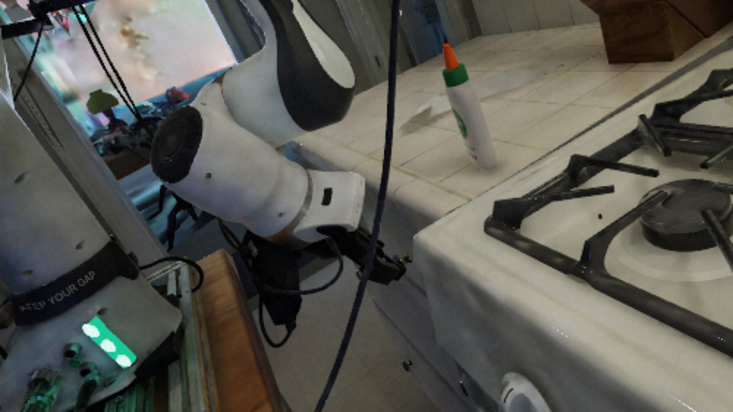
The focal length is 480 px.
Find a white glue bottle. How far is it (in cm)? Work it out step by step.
Position in the image: (466, 120)
Endpoints: (458, 85), (487, 169)
Size in pixels = √((487 - 458)² + (169 - 85)²) = 89 px
Physical size ≈ 10.1 cm
Depth = focal length × physical size / size in pixels = 480 × 10.1 / 89 = 54.5 cm
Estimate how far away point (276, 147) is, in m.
0.526
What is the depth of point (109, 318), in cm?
55.9
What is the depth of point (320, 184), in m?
0.516
